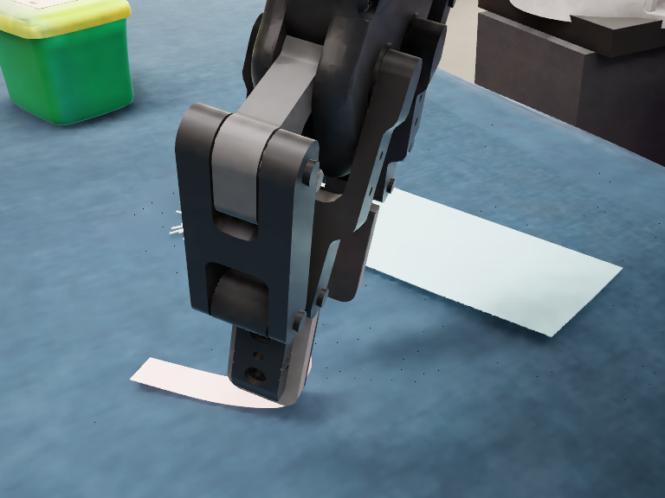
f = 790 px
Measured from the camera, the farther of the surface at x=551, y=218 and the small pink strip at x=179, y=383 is the surface at x=551, y=218.
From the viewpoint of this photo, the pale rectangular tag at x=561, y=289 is 319 millimetres away.
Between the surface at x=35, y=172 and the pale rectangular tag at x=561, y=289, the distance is 292 millimetres.
